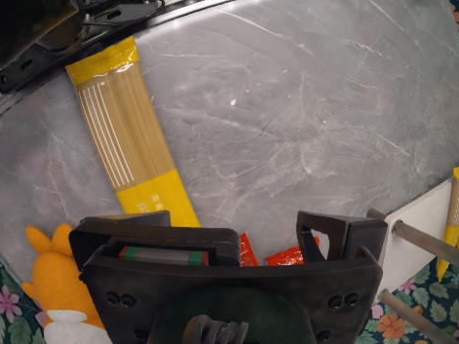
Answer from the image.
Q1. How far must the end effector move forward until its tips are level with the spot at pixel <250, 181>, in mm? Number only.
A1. 146

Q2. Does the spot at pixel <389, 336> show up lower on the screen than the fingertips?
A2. yes

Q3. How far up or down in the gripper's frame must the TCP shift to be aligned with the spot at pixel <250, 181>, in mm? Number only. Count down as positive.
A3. 16

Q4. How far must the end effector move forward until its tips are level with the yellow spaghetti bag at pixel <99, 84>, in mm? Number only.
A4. 78

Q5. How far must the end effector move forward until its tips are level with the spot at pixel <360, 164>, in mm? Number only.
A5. 204

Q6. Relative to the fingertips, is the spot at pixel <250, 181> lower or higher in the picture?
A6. higher

